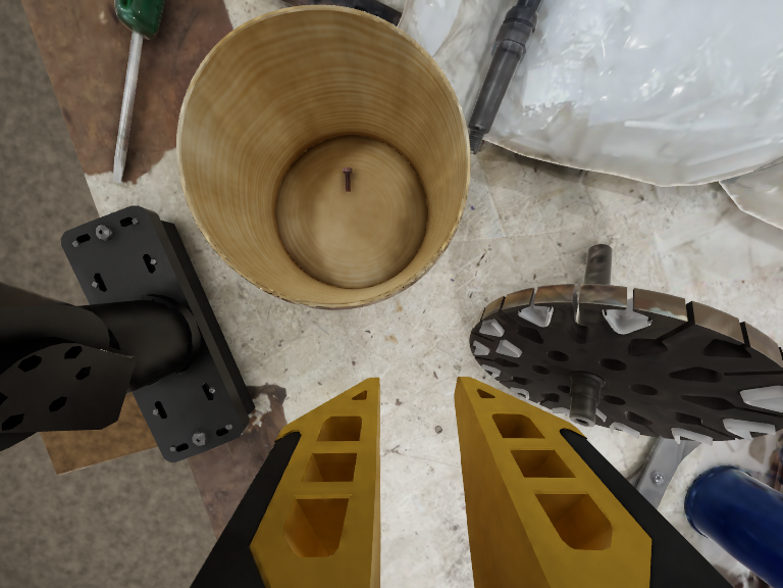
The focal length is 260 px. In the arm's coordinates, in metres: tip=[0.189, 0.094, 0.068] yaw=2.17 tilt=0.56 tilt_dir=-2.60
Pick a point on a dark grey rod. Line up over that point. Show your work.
Dark grey rod: pixel (524, 25)
Spot straight below the gripper: (397, 320)
Offset right in the picture ≈ 0.074 m
Offset up in the picture ≈ 0.193 m
Picture right, in the arm's axes = (cos(yaw), sin(yaw)) = (cos(2.17), sin(2.17)) = (-0.564, 0.826)
Picture up, in the arm's axes = (-sin(yaw), cos(yaw)) = (-0.826, -0.564)
Move = offset right × picture right + offset up × picture up = 0.074 × (-0.564, 0.826) + 0.193 × (-0.826, -0.564) = (-0.201, -0.048) m
New position = tip + move = (0.189, 0.094) + (-0.201, -0.048) = (-0.012, 0.046) m
Distance to move = √((-0.201)² + (-0.048)²) = 0.207 m
Lined up before moving (within 0.02 m)? 0.207 ≥ 0.02, so no
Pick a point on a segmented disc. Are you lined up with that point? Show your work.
Segmented disc: pixel (712, 395)
Spot straight below the gripper: (397, 320)
Offset right in the picture ≈ 0.155 m
Offset up in the picture ≈ -0.021 m
Picture right, in the arm's axes = (cos(yaw), sin(yaw)) = (cos(2.17), sin(2.17)) = (-0.564, 0.826)
Picture up, in the arm's axes = (-sin(yaw), cos(yaw)) = (-0.826, -0.564)
Move = offset right × picture right + offset up × picture up = 0.155 × (-0.564, 0.826) + (-0.021) × (-0.826, -0.564) = (-0.070, 0.140) m
New position = tip + move = (0.189, 0.094) + (-0.070, 0.140) = (0.119, 0.234) m
Distance to move = √((-0.070)² + 0.140²) = 0.157 m
Lined up (within 0.02 m)? 0.157 ≥ 0.02, so no
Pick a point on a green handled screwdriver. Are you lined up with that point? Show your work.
Green handled screwdriver: pixel (135, 20)
Spot straight below the gripper: (397, 320)
Offset right in the picture ≈ -0.202 m
Offset up in the picture ≈ 0.236 m
Picture right, in the arm's axes = (cos(yaw), sin(yaw)) = (cos(2.17), sin(2.17)) = (-0.564, 0.826)
Picture up, in the arm's axes = (-sin(yaw), cos(yaw)) = (-0.826, -0.564)
Move = offset right × picture right + offset up × picture up = -0.202 × (-0.564, 0.826) + 0.236 × (-0.826, -0.564) = (-0.081, -0.300) m
New position = tip + move = (0.189, 0.094) + (-0.081, -0.300) = (0.108, -0.206) m
Distance to move = √((-0.081)² + (-0.300)²) = 0.311 m
Lined up (within 0.02 m)? 0.311 ≥ 0.02, so no
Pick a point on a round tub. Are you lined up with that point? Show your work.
Round tub: pixel (357, 74)
Spot straight below the gripper: (397, 320)
Offset right in the picture ≈ -0.028 m
Offset up in the picture ≈ 0.163 m
Picture right, in the arm's axes = (cos(yaw), sin(yaw)) = (cos(2.17), sin(2.17)) = (-0.564, 0.826)
Picture up, in the arm's axes = (-sin(yaw), cos(yaw)) = (-0.826, -0.564)
Move = offset right × picture right + offset up × picture up = -0.028 × (-0.564, 0.826) + 0.163 × (-0.826, -0.564) = (-0.119, -0.115) m
New position = tip + move = (0.189, 0.094) + (-0.119, -0.115) = (0.070, -0.021) m
Distance to move = √((-0.119)² + (-0.115)²) = 0.165 m
Lined up (within 0.02 m)? 0.165 ≥ 0.02, so no
